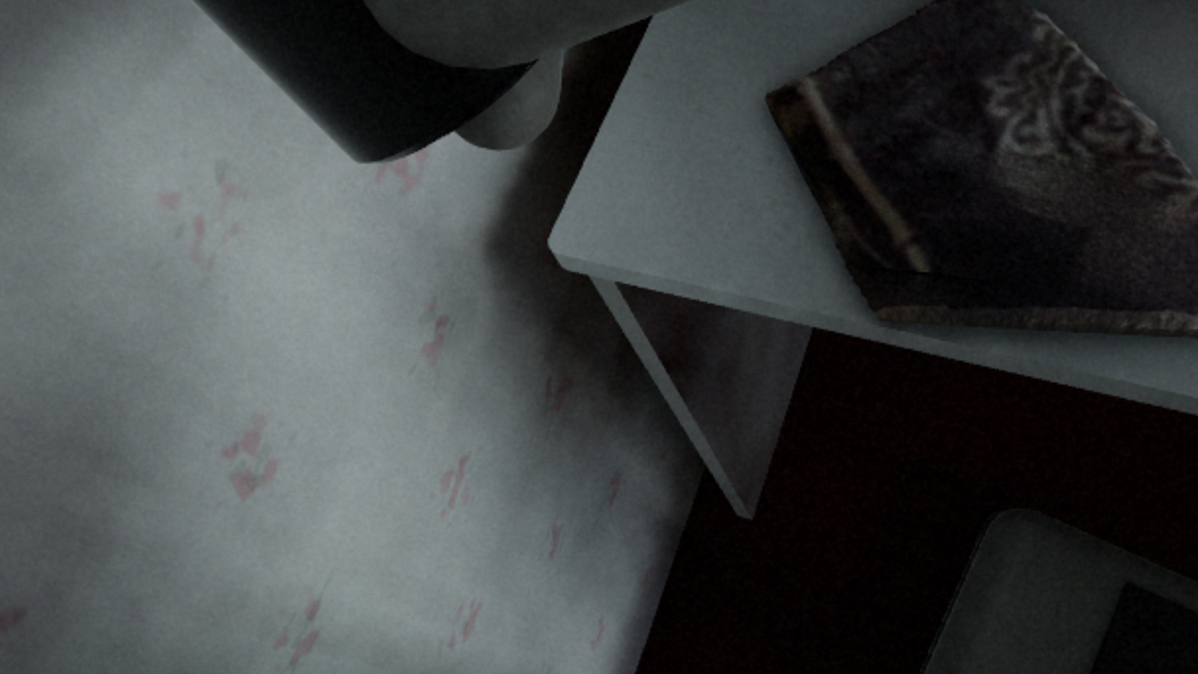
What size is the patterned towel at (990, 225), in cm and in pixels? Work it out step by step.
Real size ≈ 19.4 cm
Edge pixels: (864, 297), (1159, 130)
Size in the image = sqrt((1159 - 864)^2 + (297 - 130)^2) = 339 px
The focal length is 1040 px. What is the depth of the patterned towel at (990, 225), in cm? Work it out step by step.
Distance from the camera = focal length * real size / size in the image = 1040 * 19.4 / 339 = 59.5 cm
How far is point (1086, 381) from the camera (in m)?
0.58
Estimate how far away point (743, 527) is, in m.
1.34
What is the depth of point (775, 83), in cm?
70.4
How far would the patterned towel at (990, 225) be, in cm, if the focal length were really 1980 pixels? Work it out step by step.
Distance from the camera = focal length * real size / size in the image = 1980 * 19.4 / 339 = 113.3 cm
